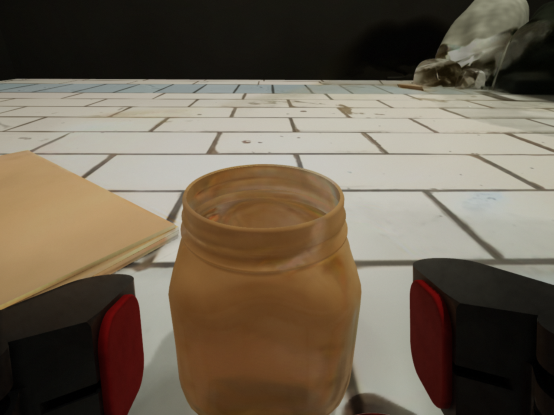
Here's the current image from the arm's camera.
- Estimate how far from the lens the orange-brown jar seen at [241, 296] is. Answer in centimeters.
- 10.1 centimetres.
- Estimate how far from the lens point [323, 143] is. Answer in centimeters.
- 52.4 centimetres.
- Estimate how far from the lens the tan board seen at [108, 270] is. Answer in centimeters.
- 22.0 centimetres.
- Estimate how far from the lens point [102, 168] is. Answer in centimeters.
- 41.3 centimetres.
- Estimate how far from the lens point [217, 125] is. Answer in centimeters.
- 63.6 centimetres.
